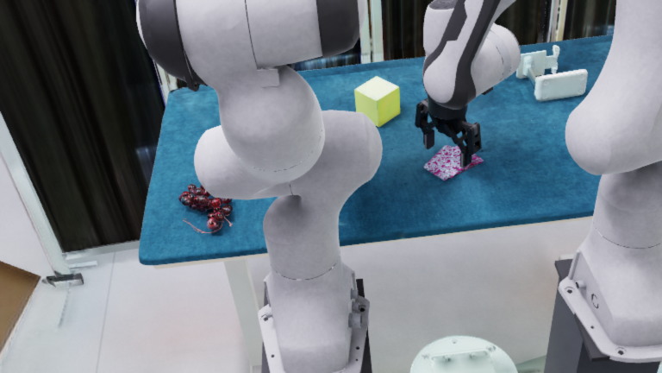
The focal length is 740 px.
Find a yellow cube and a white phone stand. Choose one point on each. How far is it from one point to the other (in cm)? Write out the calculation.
Yellow cube: pixel (382, 106), depth ≈ 159.1 cm
White phone stand: pixel (544, 91), depth ≈ 161.3 cm
Difference in the image plane ≈ 35.6 cm
Depth difference = 161.3 − 159.1 = 2.2 cm
Total distance = √(difference in the image plane² + depth difference²) = √(35.6² + 2.2²) = 35.7 cm
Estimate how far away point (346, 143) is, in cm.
96.7
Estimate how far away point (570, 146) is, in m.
0.988
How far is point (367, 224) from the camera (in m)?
1.388
